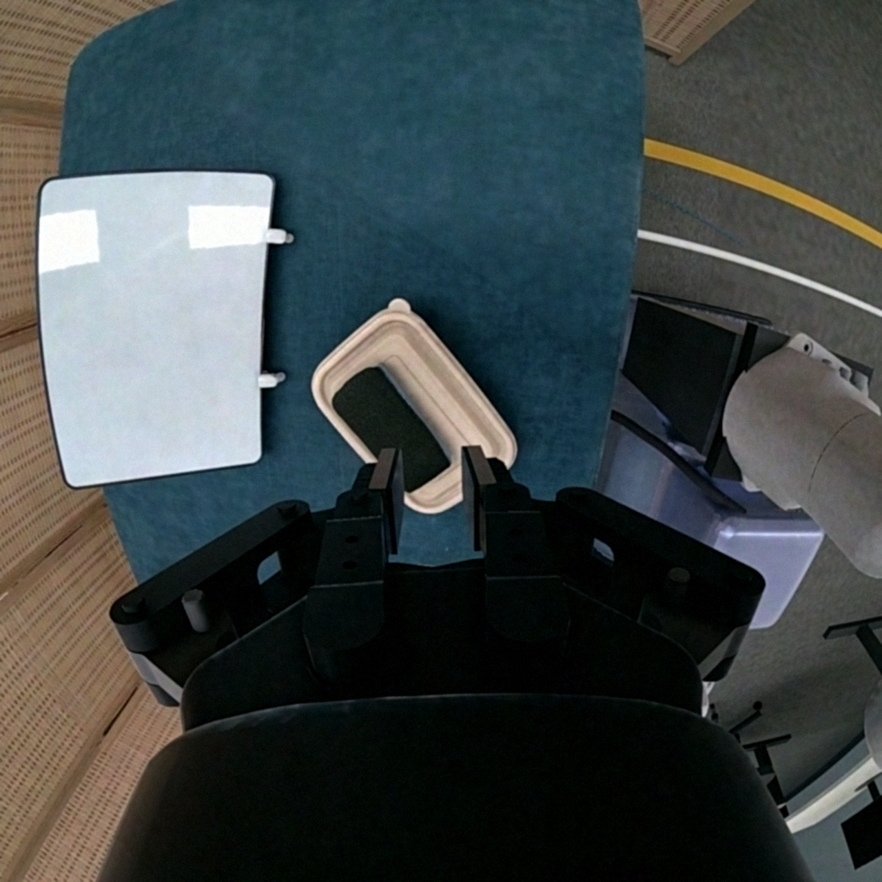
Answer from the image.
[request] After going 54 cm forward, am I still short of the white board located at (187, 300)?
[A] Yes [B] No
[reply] [B] No
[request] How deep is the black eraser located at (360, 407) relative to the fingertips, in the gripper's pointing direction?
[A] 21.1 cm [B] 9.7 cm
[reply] [A] 21.1 cm
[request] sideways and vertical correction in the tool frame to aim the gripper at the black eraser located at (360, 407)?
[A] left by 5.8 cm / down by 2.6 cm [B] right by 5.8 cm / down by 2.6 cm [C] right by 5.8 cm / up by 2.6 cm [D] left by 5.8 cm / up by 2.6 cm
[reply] [A] left by 5.8 cm / down by 2.6 cm
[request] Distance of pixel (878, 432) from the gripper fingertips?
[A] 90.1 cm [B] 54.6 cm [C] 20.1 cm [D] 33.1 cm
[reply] [D] 33.1 cm
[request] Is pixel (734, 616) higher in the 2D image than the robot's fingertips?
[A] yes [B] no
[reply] [B] no
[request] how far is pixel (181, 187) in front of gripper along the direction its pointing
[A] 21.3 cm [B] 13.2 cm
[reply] [A] 21.3 cm
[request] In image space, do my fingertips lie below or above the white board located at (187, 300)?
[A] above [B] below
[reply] [B] below
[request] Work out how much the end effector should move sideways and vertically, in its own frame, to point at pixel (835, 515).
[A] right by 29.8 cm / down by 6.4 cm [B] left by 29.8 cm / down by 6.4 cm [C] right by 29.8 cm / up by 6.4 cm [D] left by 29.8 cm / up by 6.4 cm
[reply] [A] right by 29.8 cm / down by 6.4 cm
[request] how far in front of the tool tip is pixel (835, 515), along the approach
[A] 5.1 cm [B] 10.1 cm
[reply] [A] 5.1 cm
